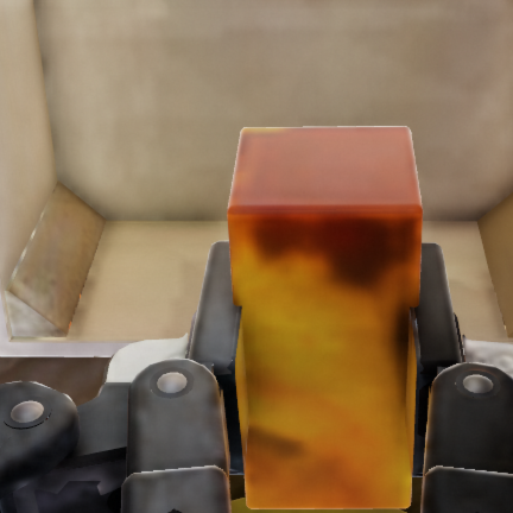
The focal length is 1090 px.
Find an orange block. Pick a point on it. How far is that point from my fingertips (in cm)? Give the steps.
Where the fingertips would meet: pixel (326, 283), depth ≈ 19.0 cm
Orange block: pixel (320, 420), depth ≈ 17.6 cm
Forward = object depth − fingertip depth = 17.6 − 19.0 = -1.4 cm
Right of the fingertips ≈ -0.1 cm
Down from the fingertips ≈ 2.2 cm
Straight-line distance = √(forward² + right² + down²) = √((-1.4)² + (-0.1)² + 2.2²) = 2.6 cm
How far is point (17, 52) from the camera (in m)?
0.24
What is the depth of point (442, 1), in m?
0.26
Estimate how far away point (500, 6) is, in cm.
25.9
